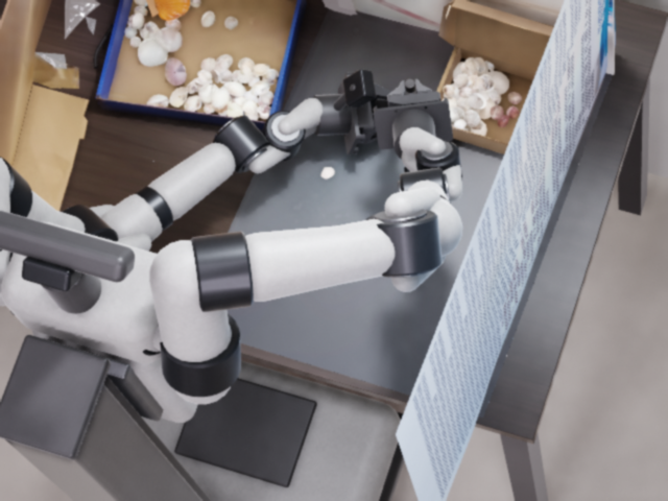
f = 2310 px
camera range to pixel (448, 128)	3.12 metres
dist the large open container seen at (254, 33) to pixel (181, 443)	0.75 metres
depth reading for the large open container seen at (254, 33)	3.38 metres
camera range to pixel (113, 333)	2.72 metres
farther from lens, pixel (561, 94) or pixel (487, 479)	Pixel (487, 479)
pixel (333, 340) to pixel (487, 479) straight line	0.77 metres
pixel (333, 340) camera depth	3.23 metres
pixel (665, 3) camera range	3.34 metres
